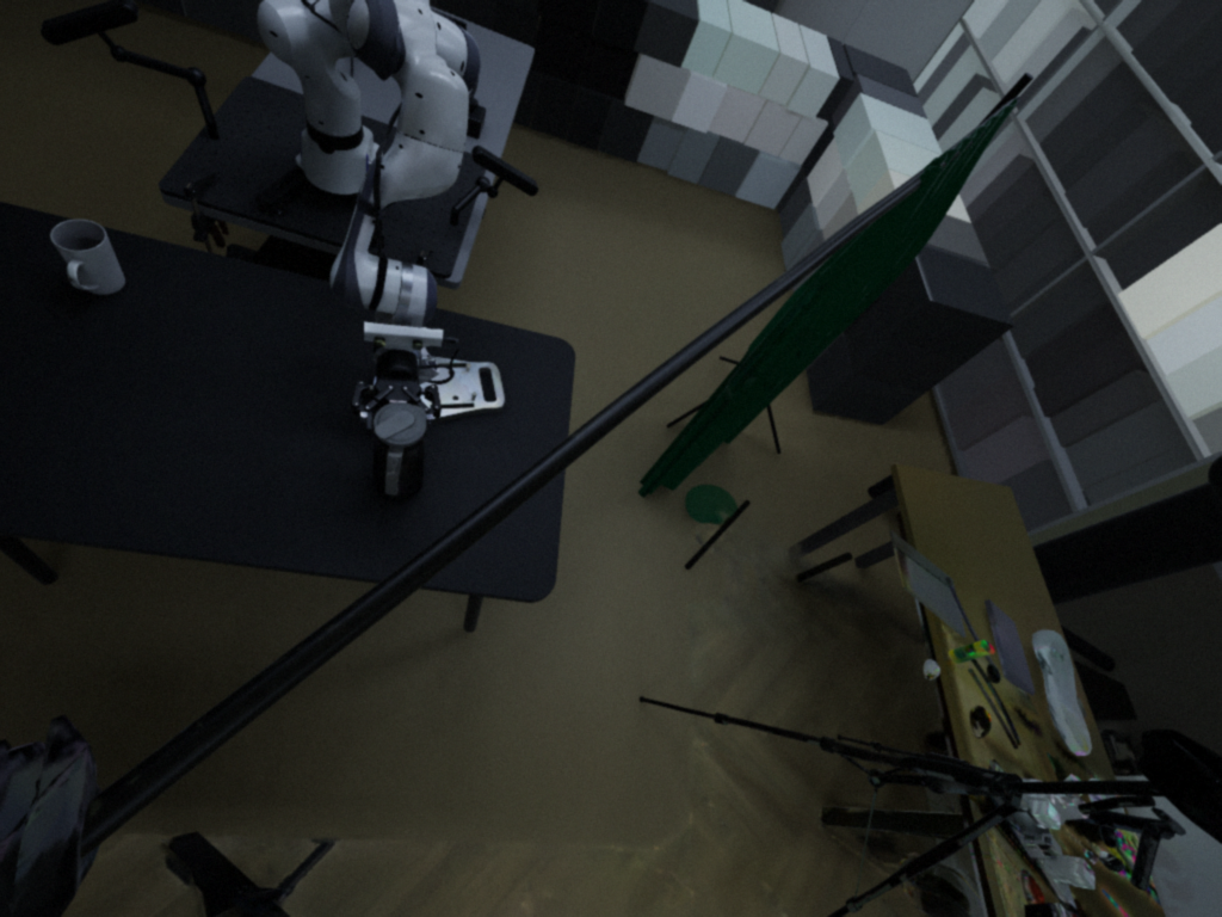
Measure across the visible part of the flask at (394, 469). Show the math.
True size ≈ 8.9 cm
Opposite edges: (373, 469), (423, 469)
Apparent size = 423 - 373 = 50 px
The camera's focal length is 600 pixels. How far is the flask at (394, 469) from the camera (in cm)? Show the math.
Distance from the camera = focal length × true size / apparent size = 600 × 8.9 / 50 = 106.8 cm
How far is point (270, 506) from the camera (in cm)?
112.8
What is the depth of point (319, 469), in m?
1.190
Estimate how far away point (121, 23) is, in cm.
109.8
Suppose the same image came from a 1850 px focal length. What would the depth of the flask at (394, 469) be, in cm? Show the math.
Distance from the camera = focal length × true size / apparent size = 1850 × 8.9 / 50 = 329.3 cm
